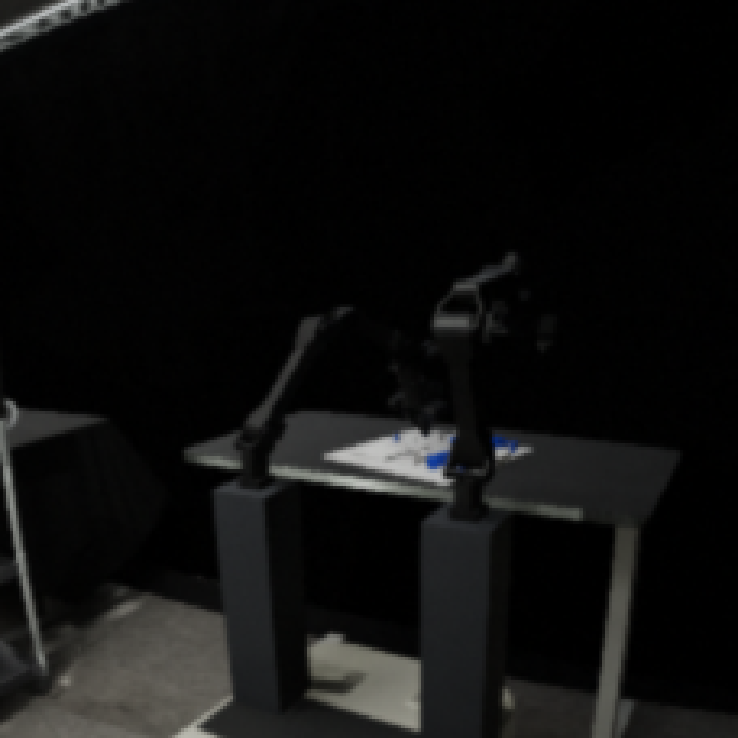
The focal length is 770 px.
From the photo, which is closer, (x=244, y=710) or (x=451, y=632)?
(x=451, y=632)

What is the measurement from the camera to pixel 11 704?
2.15m

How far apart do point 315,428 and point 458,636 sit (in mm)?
937

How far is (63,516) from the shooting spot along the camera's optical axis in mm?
2628

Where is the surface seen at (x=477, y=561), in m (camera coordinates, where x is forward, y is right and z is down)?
(1.381, 0.201, 0.355)

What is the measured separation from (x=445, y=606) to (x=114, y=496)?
183.1cm

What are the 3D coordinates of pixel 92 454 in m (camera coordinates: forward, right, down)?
(2.752, -1.041, 0.303)

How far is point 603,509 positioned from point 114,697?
5.556 ft

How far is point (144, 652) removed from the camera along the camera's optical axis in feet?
8.33

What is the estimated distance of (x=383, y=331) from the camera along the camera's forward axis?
183.9 cm

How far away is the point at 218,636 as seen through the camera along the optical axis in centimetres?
267.0

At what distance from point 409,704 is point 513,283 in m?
1.01

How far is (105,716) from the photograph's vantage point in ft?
6.95

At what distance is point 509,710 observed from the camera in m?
1.67

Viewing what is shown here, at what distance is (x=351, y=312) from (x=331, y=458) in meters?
0.37

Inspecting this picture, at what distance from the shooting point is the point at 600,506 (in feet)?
4.89

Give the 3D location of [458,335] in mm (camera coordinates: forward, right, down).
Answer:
(1310, 151, -59)

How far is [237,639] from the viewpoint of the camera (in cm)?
169.3

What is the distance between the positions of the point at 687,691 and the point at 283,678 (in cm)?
135.3
